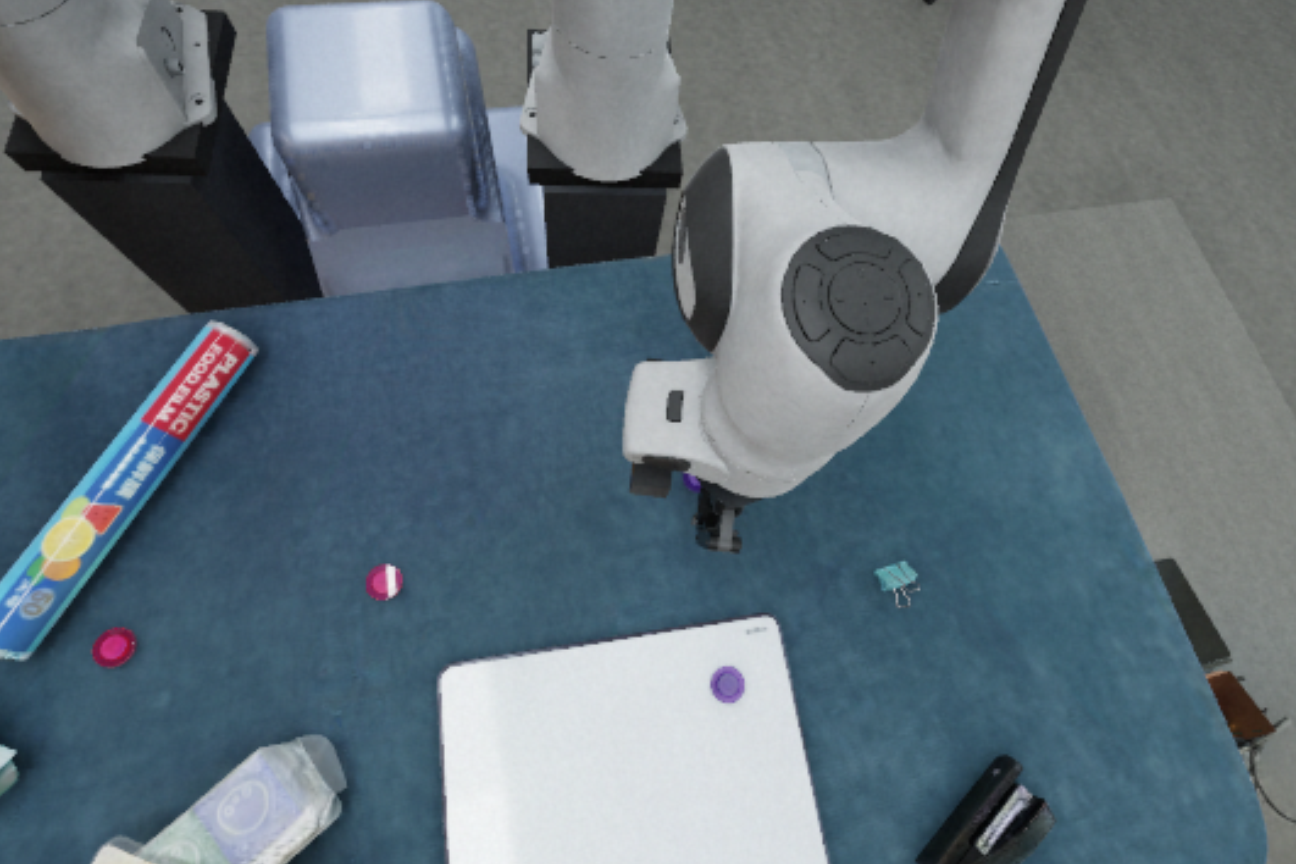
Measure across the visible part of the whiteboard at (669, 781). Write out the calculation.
Actual size ≈ 29.8 cm
Edge pixels: (444, 829), (807, 753)
Apparent size = √((807 − 444)² + (829 − 753)²) = 371 px
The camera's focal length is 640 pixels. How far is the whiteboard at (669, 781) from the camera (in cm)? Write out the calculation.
Depth = focal length × actual size ÷ apparent size = 640 × 29.8 ÷ 371 = 51.4 cm
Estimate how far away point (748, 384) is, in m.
0.302
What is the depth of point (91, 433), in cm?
57.1
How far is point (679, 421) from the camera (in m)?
0.394
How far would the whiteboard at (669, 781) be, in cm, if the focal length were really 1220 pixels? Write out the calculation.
Depth = focal length × actual size ÷ apparent size = 1220 × 29.8 ÷ 371 = 98.0 cm
